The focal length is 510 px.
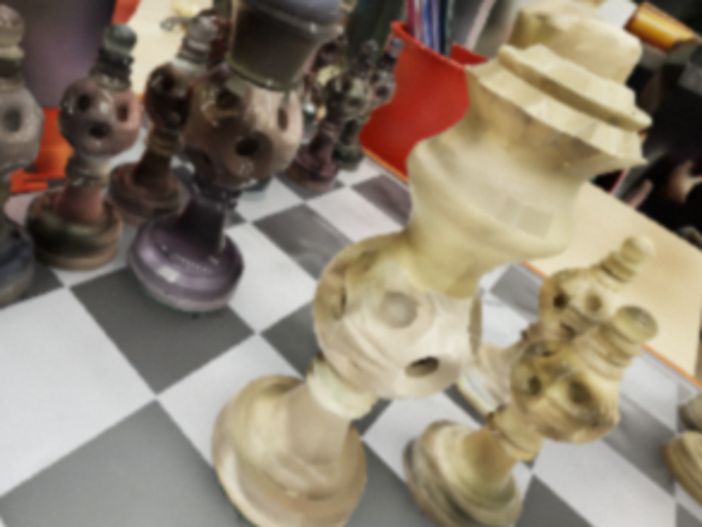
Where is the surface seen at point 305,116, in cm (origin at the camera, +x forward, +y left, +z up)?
(28.1, 2.8, 8.4)

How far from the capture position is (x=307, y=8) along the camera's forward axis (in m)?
0.10

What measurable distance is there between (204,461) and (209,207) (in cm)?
6.2

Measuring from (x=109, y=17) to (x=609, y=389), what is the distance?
0.15m

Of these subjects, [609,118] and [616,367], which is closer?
[609,118]

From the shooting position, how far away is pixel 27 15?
11.1 cm

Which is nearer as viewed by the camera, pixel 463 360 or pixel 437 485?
pixel 463 360

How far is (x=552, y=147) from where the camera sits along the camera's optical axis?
69mm

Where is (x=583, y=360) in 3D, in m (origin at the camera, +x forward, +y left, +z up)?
(0.118, -0.044, -0.019)

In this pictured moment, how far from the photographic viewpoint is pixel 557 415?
4.59 inches

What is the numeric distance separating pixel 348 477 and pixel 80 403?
61mm

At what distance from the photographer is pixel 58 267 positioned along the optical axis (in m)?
0.13

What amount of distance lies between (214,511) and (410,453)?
0.183ft

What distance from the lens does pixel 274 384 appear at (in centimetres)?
12.3

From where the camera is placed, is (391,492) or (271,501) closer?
(271,501)

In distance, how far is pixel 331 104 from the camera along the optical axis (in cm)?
22.0

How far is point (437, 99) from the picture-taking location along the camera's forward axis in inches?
11.66
